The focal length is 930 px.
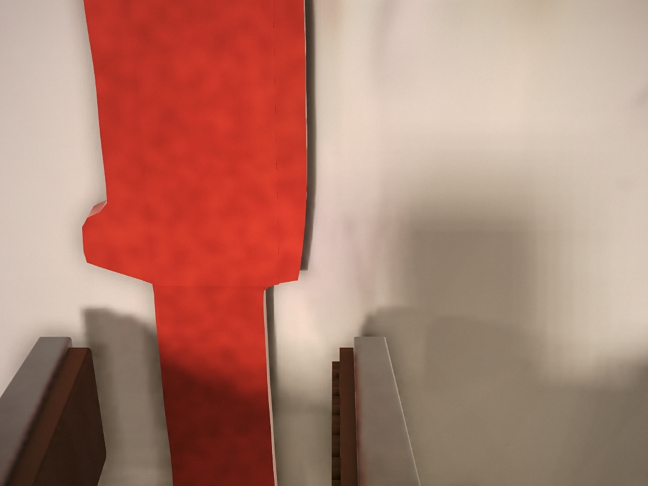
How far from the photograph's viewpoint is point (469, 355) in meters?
0.146

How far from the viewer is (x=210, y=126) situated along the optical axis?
0.406ft

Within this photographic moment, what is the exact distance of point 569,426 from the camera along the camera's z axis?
152mm

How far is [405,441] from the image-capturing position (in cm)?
11.1

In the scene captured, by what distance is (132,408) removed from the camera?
0.151 m

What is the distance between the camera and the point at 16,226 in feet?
0.447

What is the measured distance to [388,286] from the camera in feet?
0.460

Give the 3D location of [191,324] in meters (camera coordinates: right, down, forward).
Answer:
(-0.020, 0.012, 0.138)

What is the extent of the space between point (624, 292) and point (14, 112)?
92 mm

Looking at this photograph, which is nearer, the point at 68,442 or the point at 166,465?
the point at 68,442

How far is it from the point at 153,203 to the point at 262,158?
0.055 ft

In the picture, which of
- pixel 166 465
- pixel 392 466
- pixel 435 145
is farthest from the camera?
pixel 166 465

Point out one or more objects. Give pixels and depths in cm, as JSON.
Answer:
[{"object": "red caliper", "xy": [206, 205], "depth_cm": 12.9}]

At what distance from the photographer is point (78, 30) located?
0.123 metres

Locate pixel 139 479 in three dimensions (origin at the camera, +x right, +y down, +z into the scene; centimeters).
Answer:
(-3.1, 4.0, 15.8)

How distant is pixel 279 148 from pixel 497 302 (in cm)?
4.2

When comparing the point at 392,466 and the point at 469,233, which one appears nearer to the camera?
the point at 392,466

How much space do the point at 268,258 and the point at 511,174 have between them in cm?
3.6
